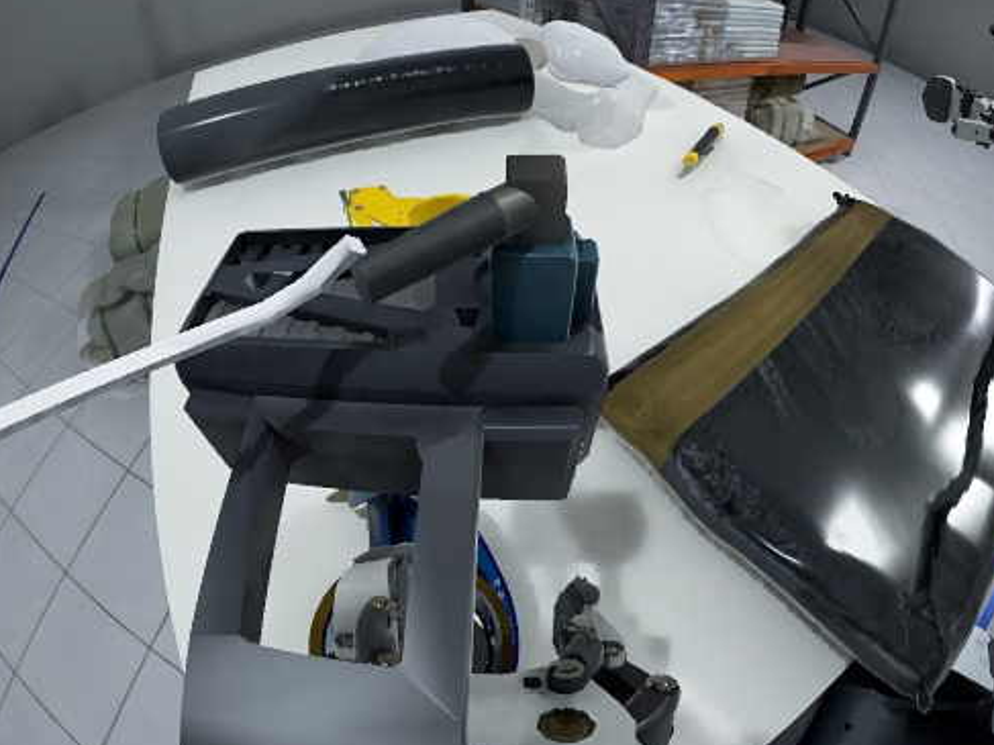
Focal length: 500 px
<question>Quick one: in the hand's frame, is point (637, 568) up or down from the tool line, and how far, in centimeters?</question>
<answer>The up/down move of the end effector in its own frame that lines it up with point (637, 568) is 2.7 cm down.</answer>
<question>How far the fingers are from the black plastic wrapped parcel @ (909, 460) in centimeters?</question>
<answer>The separation between the fingertips and the black plastic wrapped parcel @ (909, 460) measures 26.9 cm.</answer>
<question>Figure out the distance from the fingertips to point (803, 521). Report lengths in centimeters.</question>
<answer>Point (803, 521) sits 16.7 cm from the gripper's fingertips.</answer>
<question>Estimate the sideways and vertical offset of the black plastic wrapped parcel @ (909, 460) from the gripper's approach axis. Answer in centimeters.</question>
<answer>The in-plane displacement from the gripper axis to the black plastic wrapped parcel @ (909, 460) amounts to 26.2 cm to the right and 2.4 cm up.</answer>
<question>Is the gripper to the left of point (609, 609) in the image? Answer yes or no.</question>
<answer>Yes.</answer>
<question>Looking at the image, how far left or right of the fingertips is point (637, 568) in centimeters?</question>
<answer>Measured sideways from the fingers, the position of point (637, 568) is 8.4 cm to the right.</answer>
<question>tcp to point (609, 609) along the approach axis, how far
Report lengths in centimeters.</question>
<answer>The along-axis distance from the fingertips to point (609, 609) works out to 6.6 cm.</answer>
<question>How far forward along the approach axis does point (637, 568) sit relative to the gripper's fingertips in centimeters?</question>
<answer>Depth-wise, along the approach, point (637, 568) lies in front of the fingers by 8.1 cm.</answer>
